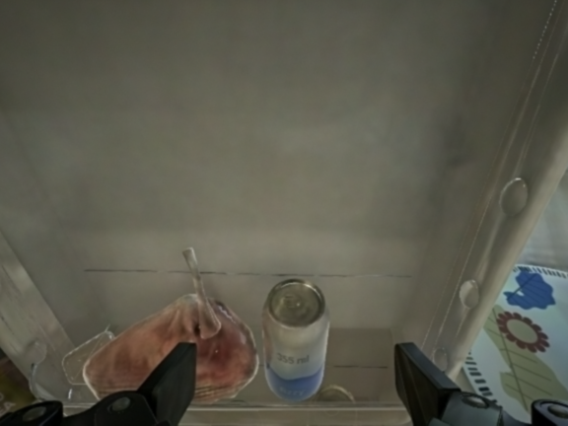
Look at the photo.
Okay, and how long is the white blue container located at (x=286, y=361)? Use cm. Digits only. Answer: 12.5
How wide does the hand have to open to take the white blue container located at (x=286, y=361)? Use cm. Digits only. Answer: 6.0
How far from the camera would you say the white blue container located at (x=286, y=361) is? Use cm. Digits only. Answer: 25.9
